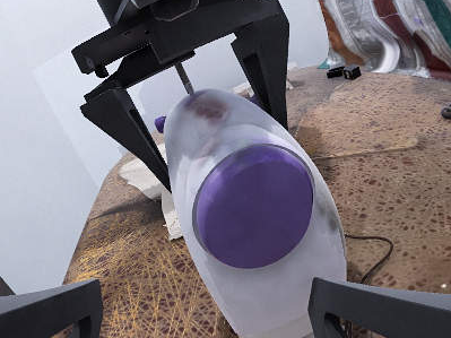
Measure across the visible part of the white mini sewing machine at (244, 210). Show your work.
True span ≈ 7.6 cm
Endpoints: (185, 240), (319, 173)
Span in pixels = √((319 - 185)² + (240 - 173)²) = 150 px
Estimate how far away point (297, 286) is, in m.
0.16
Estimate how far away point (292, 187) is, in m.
0.13
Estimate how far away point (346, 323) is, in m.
0.20
